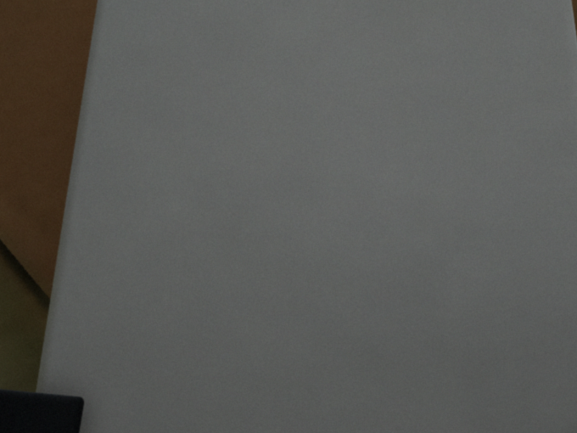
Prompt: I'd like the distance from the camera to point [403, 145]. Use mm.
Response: approximately 79 mm

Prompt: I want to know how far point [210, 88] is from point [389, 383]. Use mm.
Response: approximately 31 mm

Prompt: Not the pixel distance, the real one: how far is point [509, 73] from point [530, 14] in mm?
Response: approximately 7 mm

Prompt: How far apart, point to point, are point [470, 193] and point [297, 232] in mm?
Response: approximately 15 mm

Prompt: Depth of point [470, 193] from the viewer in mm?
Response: approximately 76 mm

